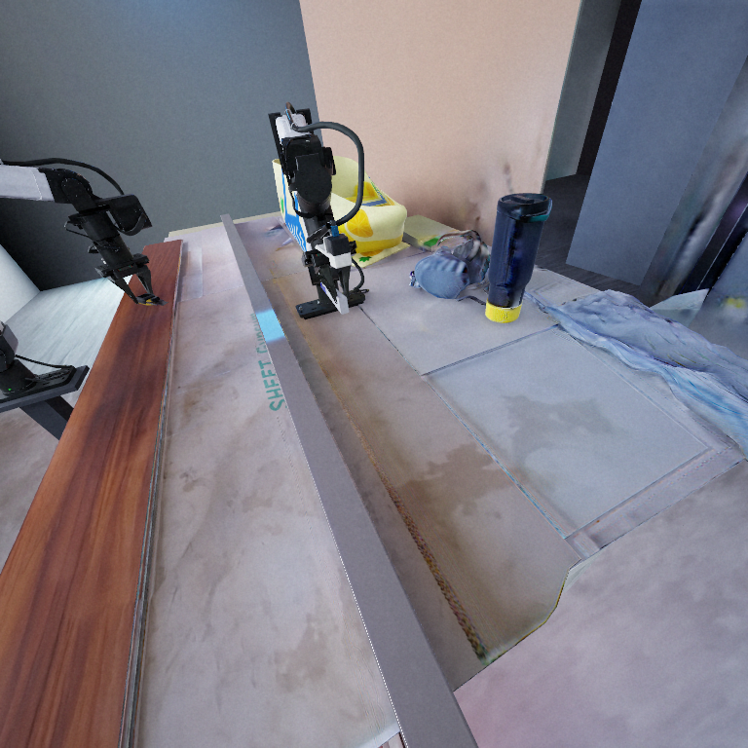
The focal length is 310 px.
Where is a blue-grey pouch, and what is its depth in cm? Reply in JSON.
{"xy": [444, 281], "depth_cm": 86.2}
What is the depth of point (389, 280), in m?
1.021
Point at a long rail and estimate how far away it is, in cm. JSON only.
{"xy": [387, 609], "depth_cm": 31.4}
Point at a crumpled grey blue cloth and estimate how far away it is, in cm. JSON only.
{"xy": [680, 362], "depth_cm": 61.2}
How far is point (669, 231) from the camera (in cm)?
141.6
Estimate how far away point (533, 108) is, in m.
0.863
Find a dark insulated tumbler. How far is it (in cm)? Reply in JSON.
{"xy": [514, 250], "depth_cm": 64.6}
